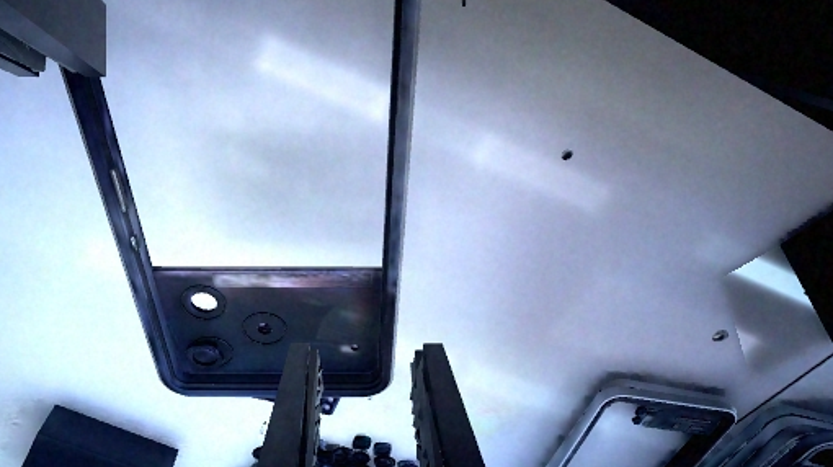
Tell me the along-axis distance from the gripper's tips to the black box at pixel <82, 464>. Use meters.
0.108 meters

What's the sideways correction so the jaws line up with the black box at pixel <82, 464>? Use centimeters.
16.3 centimeters to the left

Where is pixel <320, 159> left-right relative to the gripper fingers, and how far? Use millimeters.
17 millimeters to the left

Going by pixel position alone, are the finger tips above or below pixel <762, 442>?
above

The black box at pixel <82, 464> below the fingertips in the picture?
yes

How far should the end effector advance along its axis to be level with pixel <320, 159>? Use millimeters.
115 millimeters

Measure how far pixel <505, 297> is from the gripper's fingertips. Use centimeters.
15.5 centimeters

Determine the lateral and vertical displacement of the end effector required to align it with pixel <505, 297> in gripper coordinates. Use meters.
0.074 meters to the right, then 0.064 meters down

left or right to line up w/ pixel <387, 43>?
right

